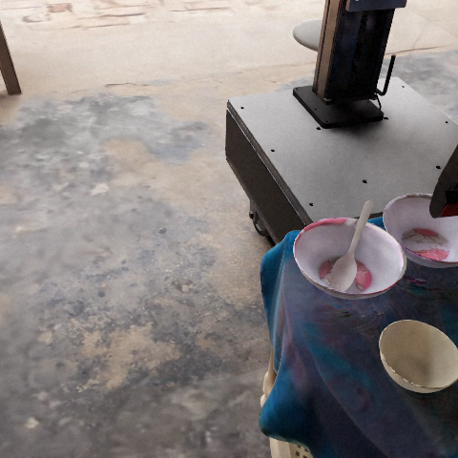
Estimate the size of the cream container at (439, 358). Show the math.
True size ~ 9.8 cm
Edges: (402, 320), (437, 391)
Size in pixels = sqrt((437 - 402)**2 + (391 - 320)**2) = 79 px
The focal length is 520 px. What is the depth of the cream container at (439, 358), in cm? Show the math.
Depth = focal length * true size / size in pixels = 520 * 9.8 / 79 = 64.5 cm
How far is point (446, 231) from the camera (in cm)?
83.7
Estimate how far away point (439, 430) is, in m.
0.58
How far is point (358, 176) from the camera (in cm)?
109.3
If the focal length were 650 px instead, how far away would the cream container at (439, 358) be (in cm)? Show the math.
Depth = focal length * true size / size in pixels = 650 * 9.8 / 79 = 80.6 cm
